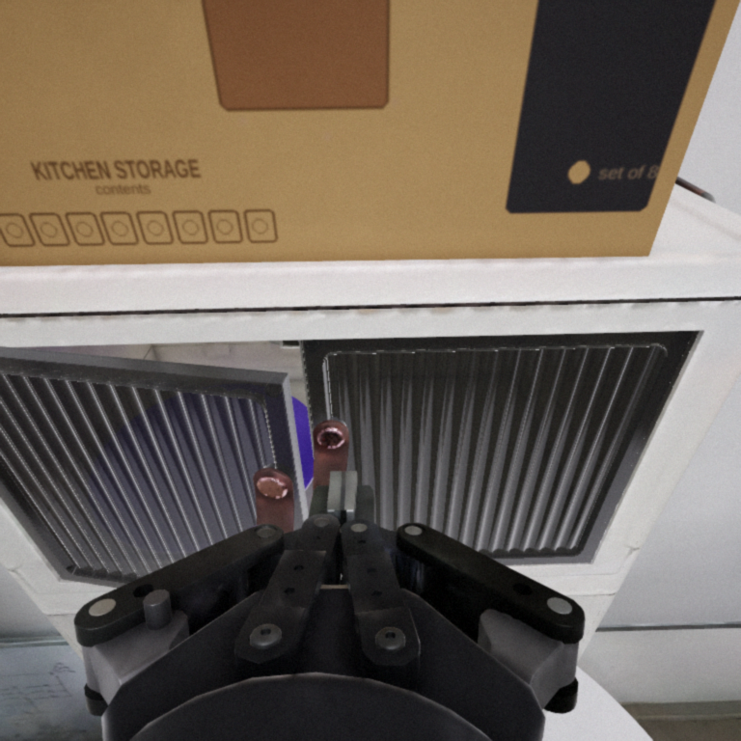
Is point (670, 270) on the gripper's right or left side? right
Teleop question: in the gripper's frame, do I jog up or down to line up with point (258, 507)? down
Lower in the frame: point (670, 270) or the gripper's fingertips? The gripper's fingertips
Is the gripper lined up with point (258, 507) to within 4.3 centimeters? No
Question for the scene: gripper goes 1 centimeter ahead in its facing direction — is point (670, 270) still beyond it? Yes
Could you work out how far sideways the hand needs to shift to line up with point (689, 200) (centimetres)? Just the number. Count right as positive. 19.6
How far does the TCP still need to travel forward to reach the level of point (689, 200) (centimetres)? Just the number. 10.4
